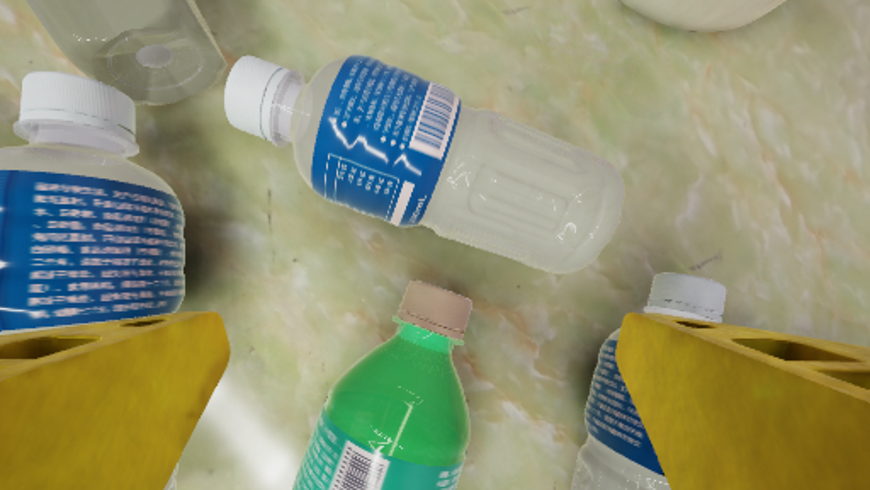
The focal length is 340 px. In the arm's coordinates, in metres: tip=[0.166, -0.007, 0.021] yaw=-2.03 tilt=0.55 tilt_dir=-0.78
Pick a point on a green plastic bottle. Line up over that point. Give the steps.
Green plastic bottle: pixel (423, 421)
Spot straight below the gripper: (400, 314)
Error right in the picture ≈ 0.007 m
Error up in the picture ≈ -0.034 m
Picture right, in the arm's axes = (cos(yaw), sin(yaw)) = (cos(-2.03), sin(-2.03)) = (-0.443, -0.896)
Picture up, in the arm's axes = (-sin(yaw), cos(yaw)) = (0.896, -0.443)
Move = error right × picture right + error up × picture up = 0.007 × (-0.443, -0.896) + (-0.034) × (0.896, -0.443) = (-0.034, 0.009) m
Target = tip + move = (0.166, -0.007) + (-0.034, 0.009) = (0.132, 0.002) m
Distance to move = √((-0.034)² + 0.009²) = 0.035 m
Lined up to begin with (within 0.02 m)? 0.035 ≥ 0.02, so no
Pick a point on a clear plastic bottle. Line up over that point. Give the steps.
Clear plastic bottle: pixel (403, 172)
Spot straight below the gripper: (400, 314)
Error right in the picture ≈ -0.002 m
Error up in the picture ≈ 0.054 m
Picture right, in the arm's axes = (cos(yaw), sin(yaw)) = (cos(-2.03), sin(-2.03)) = (-0.443, -0.896)
Picture up, in the arm's axes = (-sin(yaw), cos(yaw)) = (0.896, -0.443)
Move = error right × picture right + error up × picture up = -0.002 × (-0.443, -0.896) + 0.054 × (0.896, -0.443) = (0.049, -0.022) m
Target = tip + move = (0.166, -0.007) + (0.049, -0.022) = (0.215, -0.029) m
Distance to move = √(0.049² + (-0.022)²) = 0.054 m
Lined up to begin with (within 0.02 m)? 0.054 ≥ 0.02, so no
